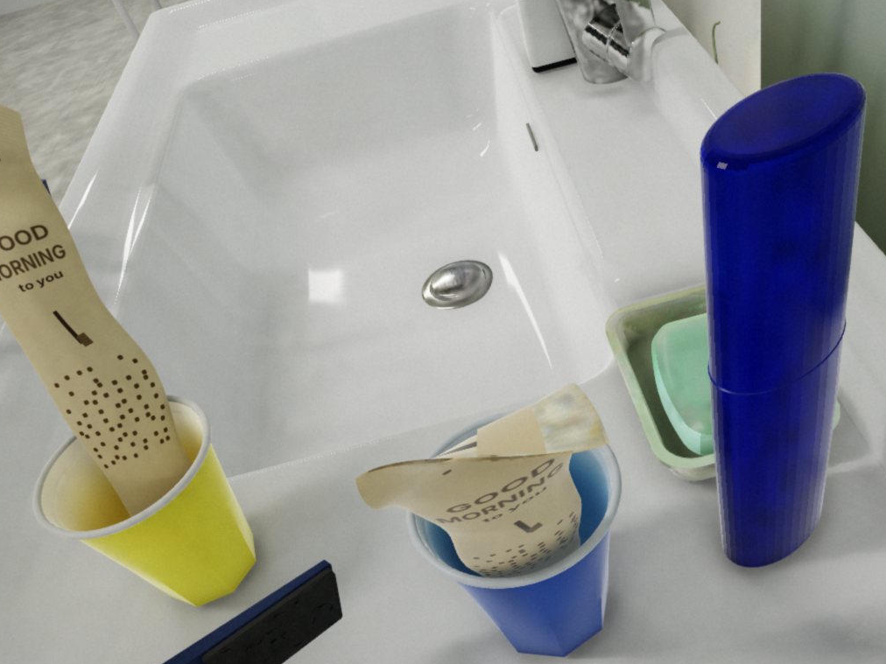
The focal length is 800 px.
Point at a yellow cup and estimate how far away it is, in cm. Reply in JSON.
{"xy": [209, 565], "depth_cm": 34.8}
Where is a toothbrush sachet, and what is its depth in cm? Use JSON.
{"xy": [3, 199], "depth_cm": 30.2}
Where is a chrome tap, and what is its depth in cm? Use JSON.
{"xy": [589, 20], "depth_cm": 57.3}
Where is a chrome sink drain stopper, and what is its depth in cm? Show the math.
Position in the image: (465, 283)
Opposite edges: (430, 290), (483, 272)
Size in the image = √((483 - 430)² + (290 - 272)²) = 56 px
Actual size ≈ 4.9 cm
Distance = focal length × actual size / size in the image = 800 × 4.9 / 56 = 70.0 cm
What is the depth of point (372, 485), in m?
0.147
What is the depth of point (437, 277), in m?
0.718
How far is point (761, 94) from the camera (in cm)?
21.6
